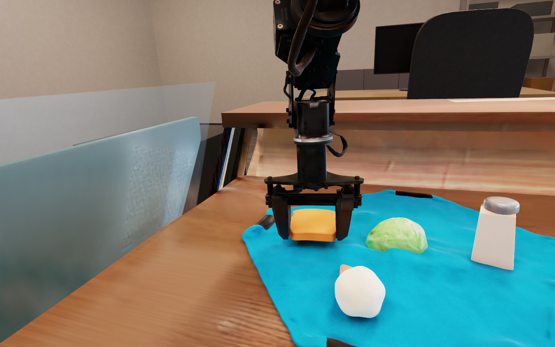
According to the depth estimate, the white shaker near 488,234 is 30.2 centimeters from the camera.
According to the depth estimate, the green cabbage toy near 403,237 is 32.5 centimeters from the camera.
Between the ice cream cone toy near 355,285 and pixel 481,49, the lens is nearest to the ice cream cone toy near 355,285.
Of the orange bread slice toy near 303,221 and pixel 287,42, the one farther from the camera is the orange bread slice toy near 303,221.
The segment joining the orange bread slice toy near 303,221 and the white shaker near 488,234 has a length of 18.2 centimeters.
